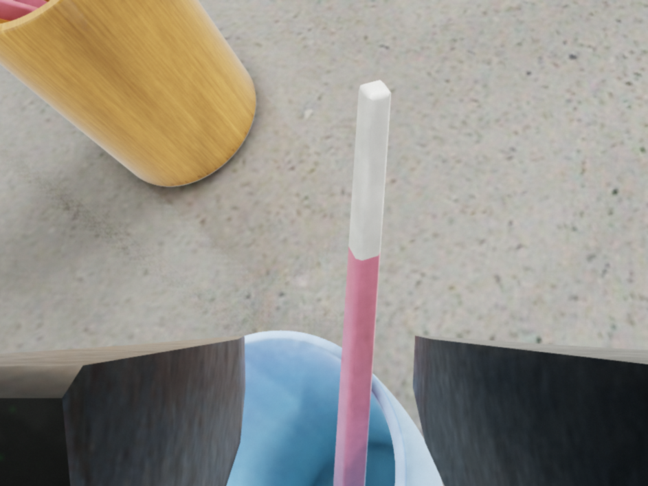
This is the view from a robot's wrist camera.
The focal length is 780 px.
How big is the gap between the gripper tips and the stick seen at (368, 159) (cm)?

3.5 centimetres

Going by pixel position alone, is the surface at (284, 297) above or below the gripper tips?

Above

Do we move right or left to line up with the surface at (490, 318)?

Right

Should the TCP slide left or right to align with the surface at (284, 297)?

Left

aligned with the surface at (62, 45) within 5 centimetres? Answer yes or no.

No

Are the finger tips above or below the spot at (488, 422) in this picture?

Above

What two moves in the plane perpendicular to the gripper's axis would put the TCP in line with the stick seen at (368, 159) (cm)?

0.7 centimetres to the right / 3.4 centimetres up

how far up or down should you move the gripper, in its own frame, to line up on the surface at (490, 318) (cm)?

5.3 centimetres down

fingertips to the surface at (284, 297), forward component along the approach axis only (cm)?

19.8 centimetres

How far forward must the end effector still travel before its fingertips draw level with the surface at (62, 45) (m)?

0.172 metres

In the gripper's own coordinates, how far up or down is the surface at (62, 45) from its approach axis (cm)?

5.1 centimetres up

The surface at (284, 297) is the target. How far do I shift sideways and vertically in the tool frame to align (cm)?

1.1 centimetres to the left / 5.8 centimetres down

